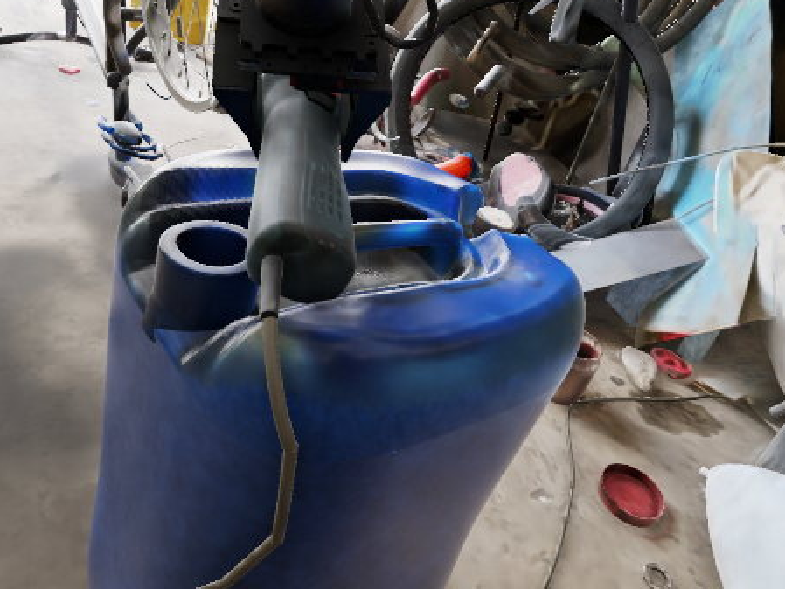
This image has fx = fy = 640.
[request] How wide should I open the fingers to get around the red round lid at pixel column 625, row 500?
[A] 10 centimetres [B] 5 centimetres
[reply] A
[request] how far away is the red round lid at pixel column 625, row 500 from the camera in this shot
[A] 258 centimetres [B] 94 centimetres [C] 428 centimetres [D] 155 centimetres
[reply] B
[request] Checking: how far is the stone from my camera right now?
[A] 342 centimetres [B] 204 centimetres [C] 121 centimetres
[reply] C
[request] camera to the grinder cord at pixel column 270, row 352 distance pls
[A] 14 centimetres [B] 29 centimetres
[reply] B
